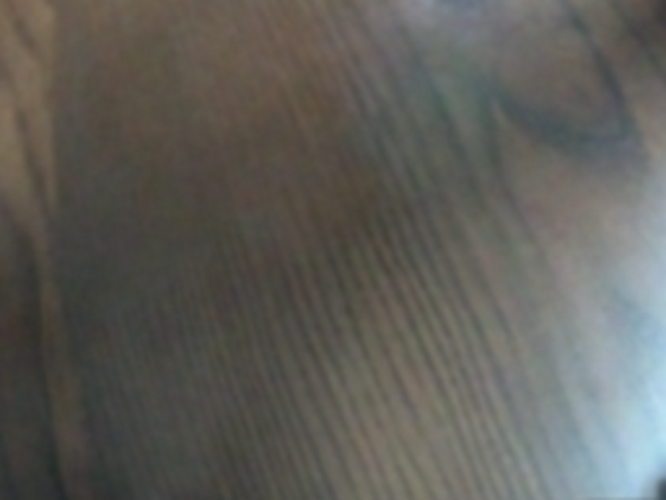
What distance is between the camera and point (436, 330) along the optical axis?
0.169 metres

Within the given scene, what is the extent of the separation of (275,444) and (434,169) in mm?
106

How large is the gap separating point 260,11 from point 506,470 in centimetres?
20.7

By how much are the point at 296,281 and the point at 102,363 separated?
0.079m

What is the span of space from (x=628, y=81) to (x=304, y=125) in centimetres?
12.7

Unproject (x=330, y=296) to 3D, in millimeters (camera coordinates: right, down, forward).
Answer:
(-1, 15, 180)

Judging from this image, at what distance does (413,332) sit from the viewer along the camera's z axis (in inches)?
6.70

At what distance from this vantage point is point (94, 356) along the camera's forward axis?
0.190m

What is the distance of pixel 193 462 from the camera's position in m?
0.170

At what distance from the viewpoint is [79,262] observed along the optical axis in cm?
20.4

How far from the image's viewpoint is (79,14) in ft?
0.849

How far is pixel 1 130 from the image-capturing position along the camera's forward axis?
241 mm

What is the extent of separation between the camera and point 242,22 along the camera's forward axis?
230mm

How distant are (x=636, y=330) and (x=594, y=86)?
93 mm

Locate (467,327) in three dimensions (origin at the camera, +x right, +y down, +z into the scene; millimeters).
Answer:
(41, 25, 167)

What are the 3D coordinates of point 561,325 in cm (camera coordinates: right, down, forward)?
(7.0, 2.5, 16.1)

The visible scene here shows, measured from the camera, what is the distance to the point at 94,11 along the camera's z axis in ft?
0.841

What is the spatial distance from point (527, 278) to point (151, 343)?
0.129m
